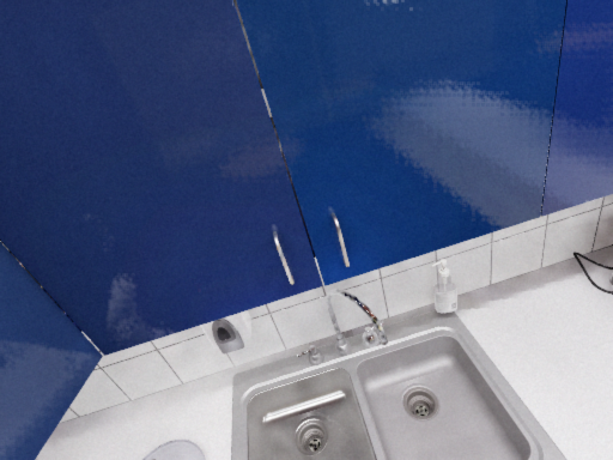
Tell me if the soap bottle seen at (448, 301) is beyond 190 cm from the camera.
no
Is pixel (439, 412) nearer to the camera than pixel (243, 92), or the other way round?
pixel (243, 92)
Pick the nearer of pixel (248, 345) and pixel (123, 151).
pixel (123, 151)
Estimate the camera's range to the grey wall fixture seen at (235, 343). Give it in centimetres.
107.6 cm
Work out whether pixel (497, 367) or pixel (79, 409) is the more distant one.
pixel (79, 409)
If I drew a straight line from the grey wall fixture seen at (235, 343) to the soap bottle seen at (448, 301), how long would it be (centimetres)?
73.9 cm
From where this photo was taken, how far away is pixel (144, 406) (centimetres)?
125.1 cm
